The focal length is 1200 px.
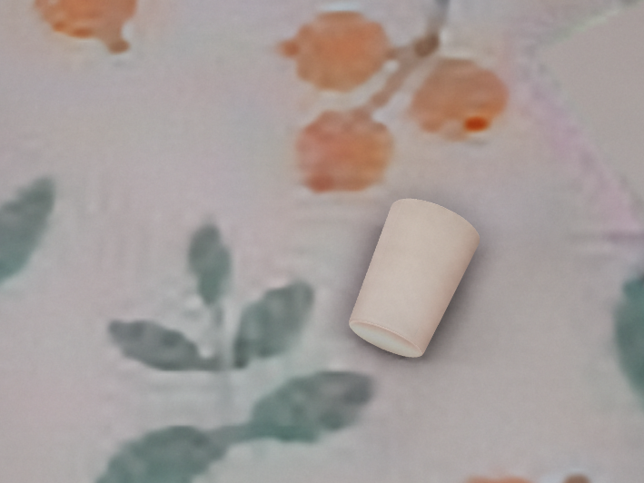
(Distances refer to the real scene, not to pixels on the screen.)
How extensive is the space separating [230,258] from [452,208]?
0.160 feet

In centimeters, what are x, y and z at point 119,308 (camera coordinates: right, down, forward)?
(-4.2, 1.4, 25.1)

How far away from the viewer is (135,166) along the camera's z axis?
0.264m

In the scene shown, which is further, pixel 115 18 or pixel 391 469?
pixel 115 18

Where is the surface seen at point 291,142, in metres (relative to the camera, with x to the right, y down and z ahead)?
(-0.007, -0.022, 0.266)

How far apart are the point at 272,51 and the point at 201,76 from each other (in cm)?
1.7

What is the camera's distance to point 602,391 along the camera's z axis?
239 millimetres

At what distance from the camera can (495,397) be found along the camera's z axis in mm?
240

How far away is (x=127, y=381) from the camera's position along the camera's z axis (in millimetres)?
244

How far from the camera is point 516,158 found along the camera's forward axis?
26.2 cm

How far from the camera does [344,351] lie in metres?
0.245

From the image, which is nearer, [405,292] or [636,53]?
[405,292]

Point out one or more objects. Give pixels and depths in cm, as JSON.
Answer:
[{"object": "beige cork", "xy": [417, 283], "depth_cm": 23.0}]

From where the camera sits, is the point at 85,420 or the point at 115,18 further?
the point at 115,18

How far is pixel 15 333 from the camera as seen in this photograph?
0.249m

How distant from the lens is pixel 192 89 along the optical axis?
0.272 metres

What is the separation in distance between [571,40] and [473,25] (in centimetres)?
2.3

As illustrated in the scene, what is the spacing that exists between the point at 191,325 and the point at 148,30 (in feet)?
0.243
